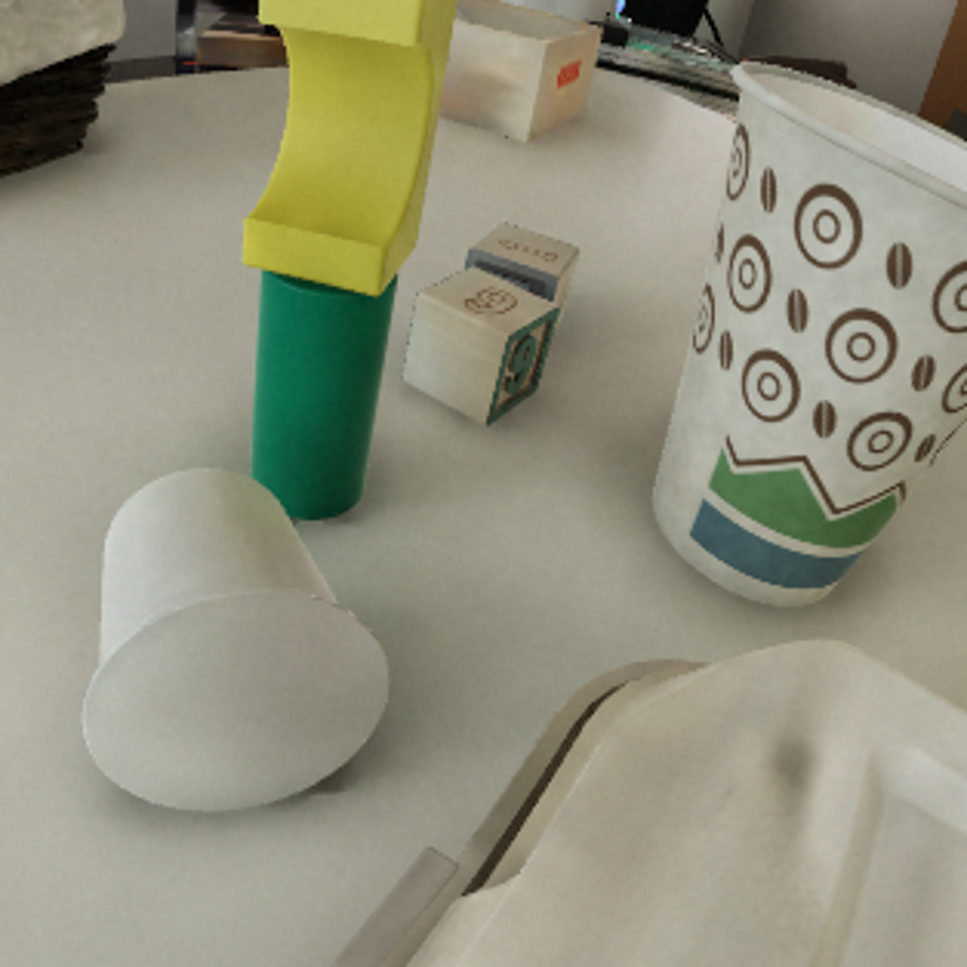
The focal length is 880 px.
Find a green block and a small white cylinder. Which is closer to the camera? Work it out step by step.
Green block: at (331, 383), depth ≈ 17.7 cm
Small white cylinder: at (226, 719), depth ≈ 13.5 cm
Compare the depths: 13.5 < 17.7
Answer: small white cylinder
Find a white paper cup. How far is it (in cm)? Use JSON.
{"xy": [900, 340], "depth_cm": 14.0}
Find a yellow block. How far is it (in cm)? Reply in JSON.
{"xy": [368, 158], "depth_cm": 15.9}
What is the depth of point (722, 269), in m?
0.171
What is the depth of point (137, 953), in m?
0.129
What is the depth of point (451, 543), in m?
0.206
